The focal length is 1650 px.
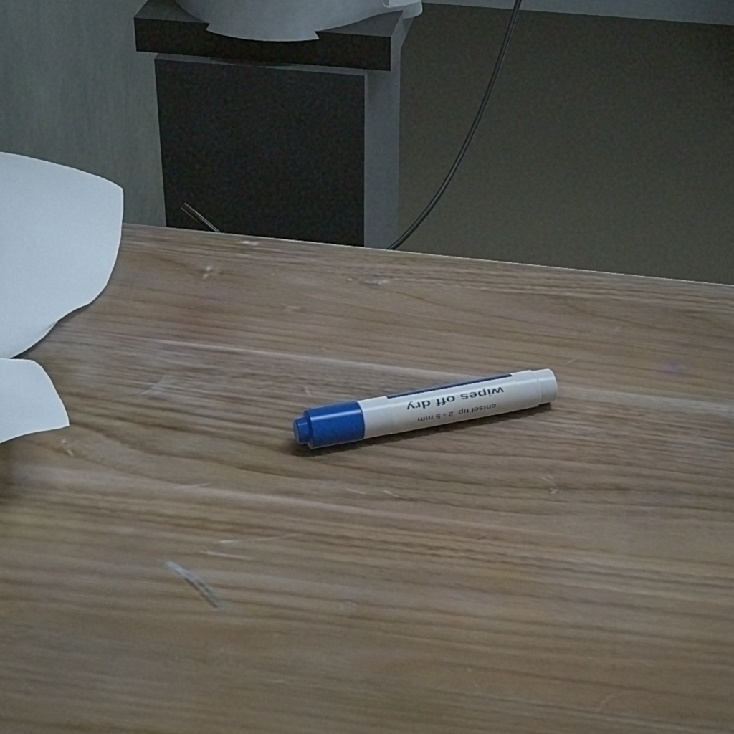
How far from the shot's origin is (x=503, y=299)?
0.823 m

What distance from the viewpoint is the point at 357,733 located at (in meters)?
0.579

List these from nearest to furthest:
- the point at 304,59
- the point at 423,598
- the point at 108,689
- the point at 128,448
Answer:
1. the point at 108,689
2. the point at 423,598
3. the point at 128,448
4. the point at 304,59

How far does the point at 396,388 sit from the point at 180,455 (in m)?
0.107

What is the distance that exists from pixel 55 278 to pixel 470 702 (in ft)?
1.095

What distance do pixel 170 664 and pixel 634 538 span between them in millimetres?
194

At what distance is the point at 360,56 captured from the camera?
3.485 ft

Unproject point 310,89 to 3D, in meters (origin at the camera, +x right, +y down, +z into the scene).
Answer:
(-0.037, -0.180, 1.071)

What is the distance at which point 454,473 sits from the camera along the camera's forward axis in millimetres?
704

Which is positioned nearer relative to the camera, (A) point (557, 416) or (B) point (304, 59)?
(A) point (557, 416)

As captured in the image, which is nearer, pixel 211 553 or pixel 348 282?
pixel 211 553

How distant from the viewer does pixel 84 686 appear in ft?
1.961

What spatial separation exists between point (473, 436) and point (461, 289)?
0.415ft

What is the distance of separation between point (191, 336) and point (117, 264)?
8.2 cm

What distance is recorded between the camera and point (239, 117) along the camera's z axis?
1.091m

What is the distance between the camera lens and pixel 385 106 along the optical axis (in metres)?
1.157

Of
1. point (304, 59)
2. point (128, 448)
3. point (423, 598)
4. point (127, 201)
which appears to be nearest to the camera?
point (423, 598)

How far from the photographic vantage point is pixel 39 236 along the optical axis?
0.830 m

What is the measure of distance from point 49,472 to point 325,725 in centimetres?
19.0

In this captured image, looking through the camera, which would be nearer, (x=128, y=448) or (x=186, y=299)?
(x=128, y=448)

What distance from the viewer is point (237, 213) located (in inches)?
44.55

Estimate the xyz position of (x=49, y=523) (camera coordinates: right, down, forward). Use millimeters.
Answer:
(-130, 64, 675)

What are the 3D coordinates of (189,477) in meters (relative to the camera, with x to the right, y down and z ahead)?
(-0.075, 0.047, 0.702)
